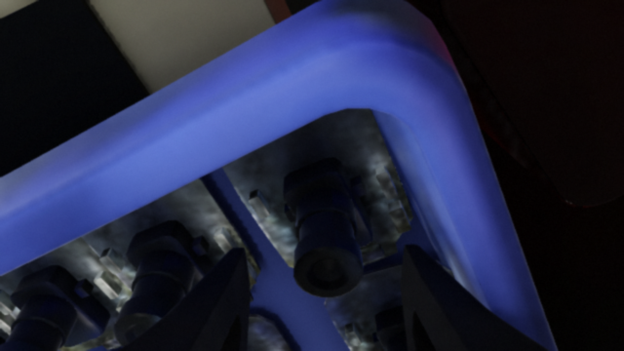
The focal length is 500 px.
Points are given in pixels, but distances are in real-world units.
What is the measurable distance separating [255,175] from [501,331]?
8.1 cm

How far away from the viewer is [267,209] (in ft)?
0.46

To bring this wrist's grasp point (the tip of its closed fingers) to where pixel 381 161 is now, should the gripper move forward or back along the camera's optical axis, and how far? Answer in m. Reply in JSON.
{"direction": "forward", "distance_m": 0.019}

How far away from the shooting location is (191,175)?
6.5 centimetres

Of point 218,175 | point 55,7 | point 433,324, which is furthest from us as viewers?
point 218,175

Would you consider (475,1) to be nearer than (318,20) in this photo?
No

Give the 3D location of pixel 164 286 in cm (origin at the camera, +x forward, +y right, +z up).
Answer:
(13.2, -3.9, -2.9)

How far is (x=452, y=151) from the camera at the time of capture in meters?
0.06

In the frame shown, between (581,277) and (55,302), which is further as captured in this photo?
(581,277)

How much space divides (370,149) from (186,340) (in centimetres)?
7.6

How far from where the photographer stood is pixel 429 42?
0.06 m

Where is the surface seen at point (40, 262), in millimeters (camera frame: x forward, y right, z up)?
(154, -84, -27)

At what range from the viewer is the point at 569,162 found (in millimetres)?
452

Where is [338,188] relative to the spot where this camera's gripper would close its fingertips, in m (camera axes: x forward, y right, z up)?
(0.015, 0.004, 0.018)

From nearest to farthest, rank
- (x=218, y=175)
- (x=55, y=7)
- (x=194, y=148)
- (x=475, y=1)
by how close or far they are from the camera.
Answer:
(x=194, y=148), (x=55, y=7), (x=218, y=175), (x=475, y=1)

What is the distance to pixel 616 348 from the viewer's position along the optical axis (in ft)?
4.40

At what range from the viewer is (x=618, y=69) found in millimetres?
406

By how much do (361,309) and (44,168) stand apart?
4.57 inches

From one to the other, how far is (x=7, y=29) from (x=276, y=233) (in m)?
0.09

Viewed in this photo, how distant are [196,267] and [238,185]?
0.092ft

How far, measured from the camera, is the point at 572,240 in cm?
113.8

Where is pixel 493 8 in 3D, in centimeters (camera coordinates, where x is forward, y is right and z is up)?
(37.9, 13.8, 12.6)

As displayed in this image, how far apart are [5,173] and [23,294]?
37 mm

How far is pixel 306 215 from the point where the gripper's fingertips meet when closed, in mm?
14

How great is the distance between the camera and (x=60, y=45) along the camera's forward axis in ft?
0.41

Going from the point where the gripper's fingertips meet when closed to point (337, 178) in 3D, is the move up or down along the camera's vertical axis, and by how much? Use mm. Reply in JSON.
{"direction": "up", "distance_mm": 20}

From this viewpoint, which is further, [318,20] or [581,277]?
[581,277]
